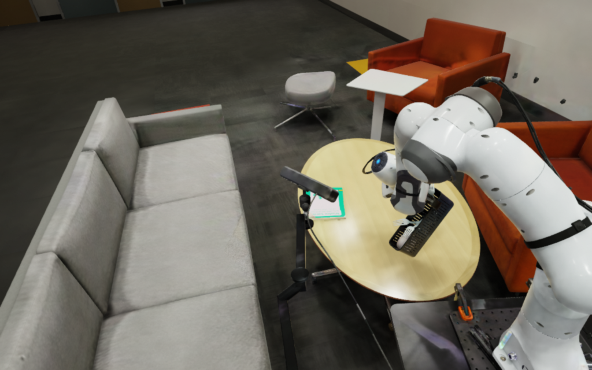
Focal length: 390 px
> What is the depth value of the side table seen at 385,82? A rough figure will do. Write numbers in words.
Two hundred sixty-nine centimetres
> Tell me which of the spot at pixel 143,304 and the spot at pixel 280,270 is more distant from the lens.
The spot at pixel 280,270
> How far is the spot at pixel 585,303 from where the picture was taken? A rough figure will do. Write numbers in words.
Sixty-four centimetres
> Camera-to-spot at pixel 108,308 range? A rough figure will do. Write numbers in words.
One hundred fifty-seven centimetres
> How far is the side table seen at 385,82 away from the spot at pixel 585,303? A rough figure will do. Write numbers in words.
Two hundred twenty-four centimetres
> Need to know the nearer one: the spot at pixel 386,285 or the spot at pixel 463,330.
The spot at pixel 463,330
